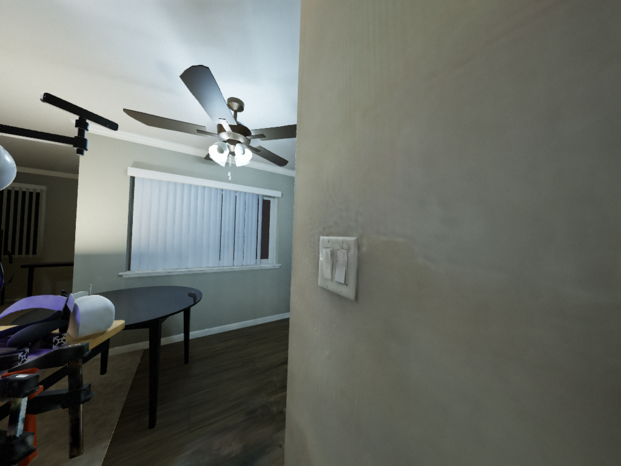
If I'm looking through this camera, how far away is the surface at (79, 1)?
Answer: 0.93 meters.
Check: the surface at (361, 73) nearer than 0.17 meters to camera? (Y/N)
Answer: N.
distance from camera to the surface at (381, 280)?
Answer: 0.31 meters.
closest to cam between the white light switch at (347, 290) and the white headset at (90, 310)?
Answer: The white light switch.
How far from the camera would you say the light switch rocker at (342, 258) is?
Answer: 0.38 meters.
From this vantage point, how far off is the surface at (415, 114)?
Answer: 0.28 meters.
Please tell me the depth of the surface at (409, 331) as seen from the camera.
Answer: 0.27 meters.
